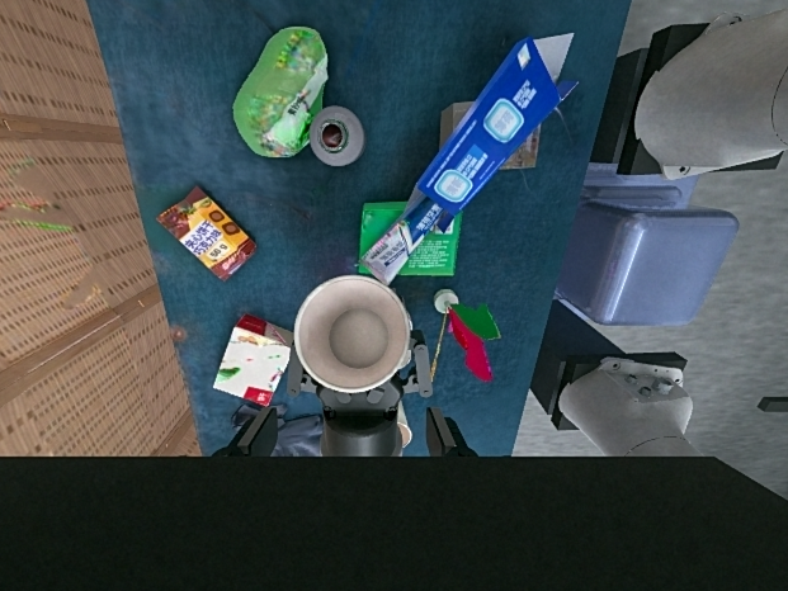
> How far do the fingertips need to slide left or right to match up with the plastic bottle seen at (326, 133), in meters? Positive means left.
0.046
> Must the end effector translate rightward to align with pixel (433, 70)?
yep
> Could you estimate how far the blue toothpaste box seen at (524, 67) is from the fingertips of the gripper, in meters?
0.366
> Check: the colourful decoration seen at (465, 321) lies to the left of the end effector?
nope
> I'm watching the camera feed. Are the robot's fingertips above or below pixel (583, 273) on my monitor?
below
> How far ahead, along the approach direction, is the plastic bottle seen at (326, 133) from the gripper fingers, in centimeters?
24.7
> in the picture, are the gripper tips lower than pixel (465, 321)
yep
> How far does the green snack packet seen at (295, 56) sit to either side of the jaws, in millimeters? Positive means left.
80
